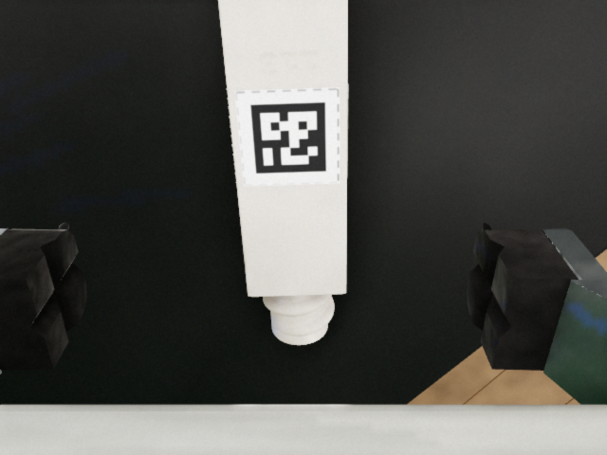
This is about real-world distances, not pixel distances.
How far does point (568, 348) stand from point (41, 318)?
0.264ft

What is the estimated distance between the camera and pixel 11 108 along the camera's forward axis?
0.178 m

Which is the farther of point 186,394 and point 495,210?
point 186,394

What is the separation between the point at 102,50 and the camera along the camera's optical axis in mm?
169

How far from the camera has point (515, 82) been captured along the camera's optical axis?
0.175 m

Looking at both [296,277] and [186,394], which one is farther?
[186,394]

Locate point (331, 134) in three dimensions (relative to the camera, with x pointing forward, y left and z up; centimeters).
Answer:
(14.9, -0.8, 2.5)

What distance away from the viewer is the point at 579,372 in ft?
0.268

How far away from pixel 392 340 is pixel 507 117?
9.9 cm

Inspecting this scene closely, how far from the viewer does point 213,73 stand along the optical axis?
0.567ft

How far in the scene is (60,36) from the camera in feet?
0.548

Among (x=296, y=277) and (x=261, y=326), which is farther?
(x=261, y=326)

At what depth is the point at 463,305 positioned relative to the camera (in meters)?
0.217

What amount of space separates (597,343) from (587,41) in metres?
0.125

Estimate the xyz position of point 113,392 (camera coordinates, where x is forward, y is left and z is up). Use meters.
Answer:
(0.239, 0.082, -0.071)

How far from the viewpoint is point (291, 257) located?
16.8 cm

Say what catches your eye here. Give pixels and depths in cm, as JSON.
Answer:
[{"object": "white rectangular block", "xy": [285, 241], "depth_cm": 16.5}]
